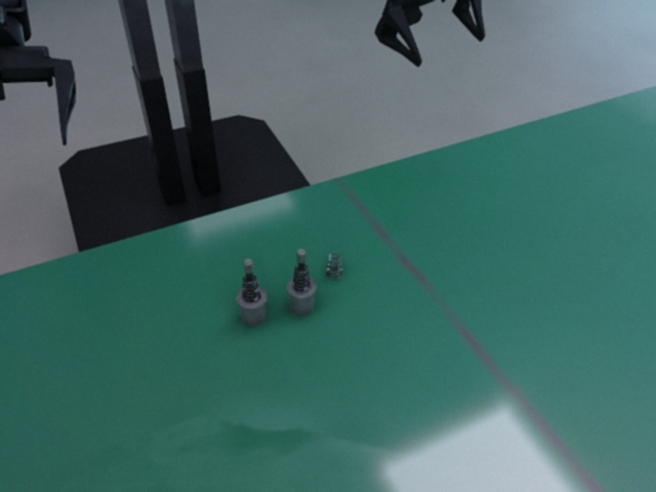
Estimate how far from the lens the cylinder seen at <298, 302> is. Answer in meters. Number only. 0.584
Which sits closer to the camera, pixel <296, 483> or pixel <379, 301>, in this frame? pixel <296, 483>
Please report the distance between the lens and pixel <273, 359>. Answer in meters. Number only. 0.562
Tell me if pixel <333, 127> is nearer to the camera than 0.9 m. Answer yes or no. No.
